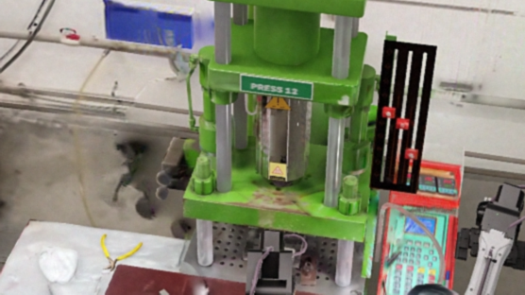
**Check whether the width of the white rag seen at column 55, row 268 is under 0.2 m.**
Yes.

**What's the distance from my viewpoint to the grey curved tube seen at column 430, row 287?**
2.14 m.

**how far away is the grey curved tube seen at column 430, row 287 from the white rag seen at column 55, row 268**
1.00 m.

